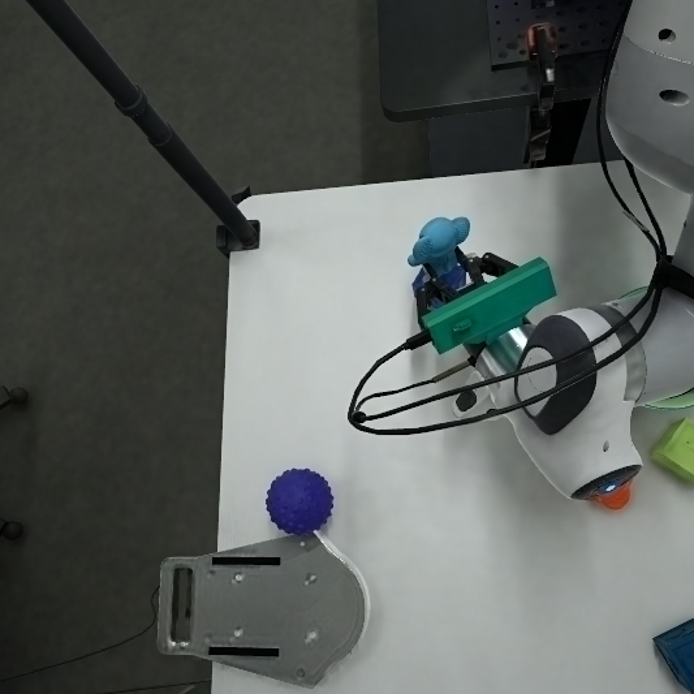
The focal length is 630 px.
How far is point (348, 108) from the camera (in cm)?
183.6
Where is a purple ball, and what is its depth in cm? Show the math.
Pixel: (302, 495)
Edges: (294, 534), (305, 468)
Span in pixels = √((305 - 294)² + (534 - 468)²) = 67 px
Actual span ≈ 8.2 cm
Depth = focal length · actual span / span in pixels = 630 · 8.2 / 67 = 77.1 cm
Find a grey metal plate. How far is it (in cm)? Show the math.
Pixel: (280, 608)
Edges: (158, 601), (367, 612)
Span in pixels = √((367 - 158)² + (612 - 601)²) = 209 px
Actual span ≈ 28.1 cm
Depth = focal length · actual span / span in pixels = 630 · 28.1 / 209 = 84.7 cm
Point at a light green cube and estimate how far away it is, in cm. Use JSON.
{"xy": [686, 439], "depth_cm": 73.5}
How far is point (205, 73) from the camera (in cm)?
196.4
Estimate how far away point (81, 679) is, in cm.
161.2
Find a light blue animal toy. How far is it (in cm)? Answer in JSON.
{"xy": [443, 245], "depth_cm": 72.7}
